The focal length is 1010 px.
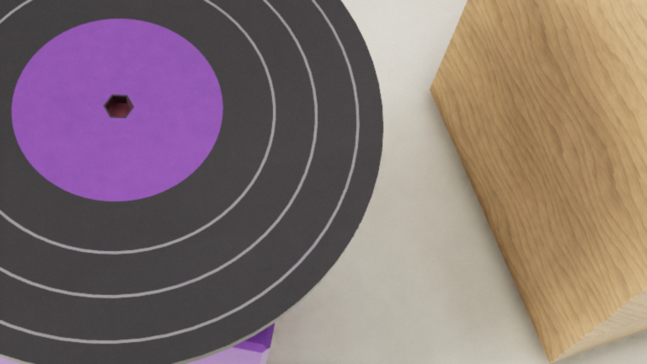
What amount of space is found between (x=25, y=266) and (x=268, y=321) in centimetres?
6.4

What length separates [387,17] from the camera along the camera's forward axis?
1.795 feet

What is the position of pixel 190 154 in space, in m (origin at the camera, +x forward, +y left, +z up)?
(0.278, 0.037, 0.008)

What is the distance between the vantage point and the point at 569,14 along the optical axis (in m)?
0.375

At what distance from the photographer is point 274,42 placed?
0.972ft

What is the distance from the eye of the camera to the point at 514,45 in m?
0.424

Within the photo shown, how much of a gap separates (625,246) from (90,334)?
0.704 feet

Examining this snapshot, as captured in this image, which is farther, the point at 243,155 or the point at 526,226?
the point at 526,226

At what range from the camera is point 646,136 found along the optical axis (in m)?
0.348

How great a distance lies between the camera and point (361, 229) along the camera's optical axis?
0.493 m

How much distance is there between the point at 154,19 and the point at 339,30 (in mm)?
55

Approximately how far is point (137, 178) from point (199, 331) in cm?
4.6

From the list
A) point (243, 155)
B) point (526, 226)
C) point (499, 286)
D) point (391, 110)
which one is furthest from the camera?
point (391, 110)

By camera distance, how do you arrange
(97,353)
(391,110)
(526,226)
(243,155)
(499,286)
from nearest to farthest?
1. (97,353)
2. (243,155)
3. (526,226)
4. (499,286)
5. (391,110)

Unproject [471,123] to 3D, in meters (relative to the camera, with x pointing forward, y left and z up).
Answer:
(0.489, -0.072, 0.028)

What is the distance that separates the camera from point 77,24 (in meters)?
0.291

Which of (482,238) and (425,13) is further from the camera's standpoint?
(425,13)

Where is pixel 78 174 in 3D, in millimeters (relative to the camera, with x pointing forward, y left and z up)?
(272, 66, 2)

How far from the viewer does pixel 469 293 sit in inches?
19.13

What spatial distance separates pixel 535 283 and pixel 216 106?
0.765 ft

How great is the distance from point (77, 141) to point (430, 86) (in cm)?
28.7

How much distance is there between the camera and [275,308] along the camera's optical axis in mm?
263
